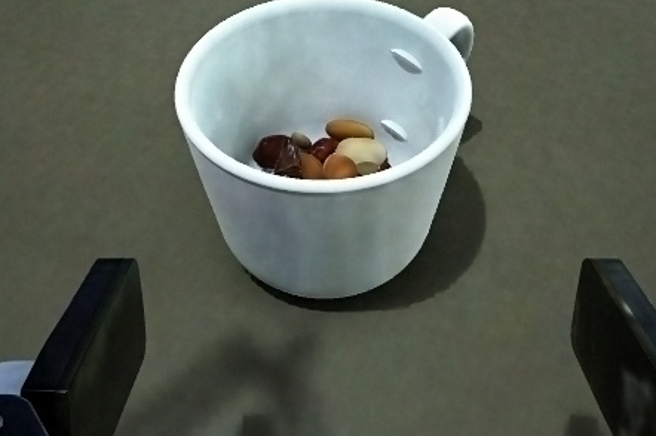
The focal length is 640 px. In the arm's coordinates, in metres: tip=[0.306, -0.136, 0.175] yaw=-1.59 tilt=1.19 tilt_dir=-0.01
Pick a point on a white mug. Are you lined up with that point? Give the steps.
White mug: pixel (220, 95)
Where the gripper would land if it went straight down: (348, 406)
Gap right in the picture ≈ -0.045 m
Gap up in the picture ≈ 0.087 m
Picture right, in the arm's axes = (cos(yaw), sin(yaw)) = (cos(-1.59), sin(-1.59)) = (-0.019, -1.000)
Picture up, in the arm's axes = (-sin(yaw), cos(yaw)) = (1.000, -0.019)
Move = gap right × picture right + gap up × picture up = -0.045 × (-0.019, -1.000) + 0.087 × (1.000, -0.019) = (0.088, 0.043) m
Target = tip + move = (0.306, -0.136) + (0.088, 0.043) = (0.394, -0.093) m
Distance to move = √(0.088² + 0.043²) = 0.098 m
Lined up (within 0.02 m)? 0.098 ≥ 0.02, so no
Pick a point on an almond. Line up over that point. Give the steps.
Almond: pixel (343, 129)
Where the gripper would land if it went straight down: (348, 406)
Gap right in the picture ≈ -0.001 m
Gap up in the picture ≈ 0.099 m
Picture right, in the arm's axes = (cos(yaw), sin(yaw)) = (cos(-1.59), sin(-1.59)) = (-0.019, -1.000)
Picture up, in the arm's axes = (-sin(yaw), cos(yaw)) = (1.000, -0.019)
Move = gap right × picture right + gap up × picture up = -0.001 × (-0.019, -1.000) + 0.099 × (1.000, -0.019) = (0.099, -0.001) m
Target = tip + move = (0.306, -0.136) + (0.099, -0.001) = (0.405, -0.137) m
Distance to move = √(0.099² + (-0.001)²) = 0.099 m
Lined up to begin with (within 0.02 m)? 0.099 ≥ 0.02, so no
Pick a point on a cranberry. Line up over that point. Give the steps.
Cranberry: pixel (266, 153)
Where the gripper would land if it went straight down: (348, 406)
Gap right in the picture ≈ -0.031 m
Gap up in the picture ≈ 0.088 m
Picture right, in the arm's axes = (cos(yaw), sin(yaw)) = (cos(-1.59), sin(-1.59)) = (-0.019, -1.000)
Picture up, in the arm's axes = (-sin(yaw), cos(yaw)) = (1.000, -0.019)
Move = gap right × picture right + gap up × picture up = -0.031 × (-0.019, -1.000) + 0.088 × (1.000, -0.019) = (0.089, 0.029) m
Target = tip + move = (0.306, -0.136) + (0.089, 0.029) = (0.395, -0.107) m
Distance to move = √(0.089² + 0.029²) = 0.094 m
Lined up to begin with (within 0.02 m)? 0.094 ≥ 0.02, so no
